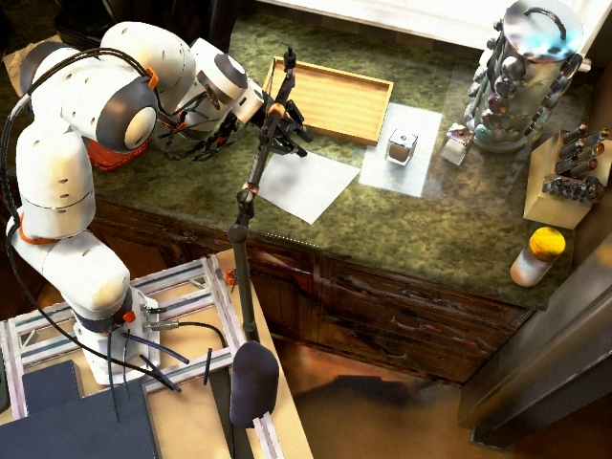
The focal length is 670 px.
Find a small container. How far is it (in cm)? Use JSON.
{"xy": [448, 152], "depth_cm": 158.2}
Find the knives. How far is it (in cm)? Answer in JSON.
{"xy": [592, 163], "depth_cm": 126.1}
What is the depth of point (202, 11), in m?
1.71
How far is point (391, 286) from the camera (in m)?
1.63
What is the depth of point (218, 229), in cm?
160.2
